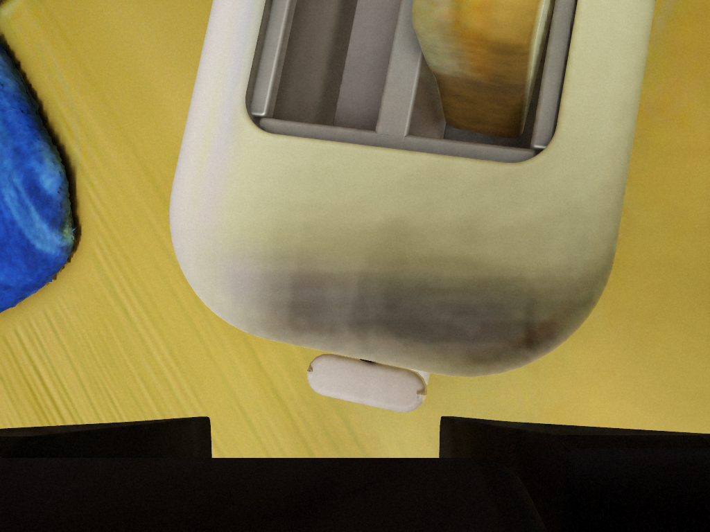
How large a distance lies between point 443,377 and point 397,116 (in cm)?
17.8

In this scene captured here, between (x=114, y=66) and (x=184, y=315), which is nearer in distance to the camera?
(x=184, y=315)

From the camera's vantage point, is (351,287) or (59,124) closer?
(351,287)

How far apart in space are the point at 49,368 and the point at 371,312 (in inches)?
10.92

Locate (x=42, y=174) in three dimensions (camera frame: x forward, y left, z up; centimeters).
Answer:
(37.7, 17.4, 5.1)

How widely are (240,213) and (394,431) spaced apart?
0.18m

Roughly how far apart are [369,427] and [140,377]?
0.434 feet

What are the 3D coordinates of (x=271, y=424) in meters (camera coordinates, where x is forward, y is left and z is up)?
(0.357, 0.044, -0.083)

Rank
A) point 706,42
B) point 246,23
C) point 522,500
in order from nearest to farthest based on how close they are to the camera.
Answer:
point 522,500 < point 246,23 < point 706,42

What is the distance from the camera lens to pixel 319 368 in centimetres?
22.4

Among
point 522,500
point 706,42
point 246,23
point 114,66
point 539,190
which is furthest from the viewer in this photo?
point 114,66

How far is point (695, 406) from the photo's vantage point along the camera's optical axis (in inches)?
12.35

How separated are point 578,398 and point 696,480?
0.885 ft

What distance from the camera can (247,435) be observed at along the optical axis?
359 mm

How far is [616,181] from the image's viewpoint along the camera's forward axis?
0.582ft

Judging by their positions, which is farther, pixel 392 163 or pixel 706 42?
pixel 706 42

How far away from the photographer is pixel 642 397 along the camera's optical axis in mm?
319

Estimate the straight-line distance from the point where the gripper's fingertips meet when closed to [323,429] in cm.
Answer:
21.0

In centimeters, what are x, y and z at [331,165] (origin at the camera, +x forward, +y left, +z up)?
(19.2, 0.7, 2.8)

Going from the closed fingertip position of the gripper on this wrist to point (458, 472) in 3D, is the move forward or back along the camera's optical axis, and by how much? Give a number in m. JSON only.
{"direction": "back", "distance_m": 0.082}

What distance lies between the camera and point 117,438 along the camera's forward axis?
93 mm

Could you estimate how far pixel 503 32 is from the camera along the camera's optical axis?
15.6 centimetres

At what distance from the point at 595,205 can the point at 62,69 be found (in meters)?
0.36

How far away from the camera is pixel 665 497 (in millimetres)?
69

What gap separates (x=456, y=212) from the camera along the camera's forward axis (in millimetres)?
183

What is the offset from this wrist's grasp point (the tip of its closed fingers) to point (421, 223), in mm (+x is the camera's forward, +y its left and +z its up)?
(38, -24, 50)

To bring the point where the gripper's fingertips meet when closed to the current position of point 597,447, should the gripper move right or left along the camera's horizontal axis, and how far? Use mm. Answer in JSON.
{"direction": "right", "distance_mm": 31}
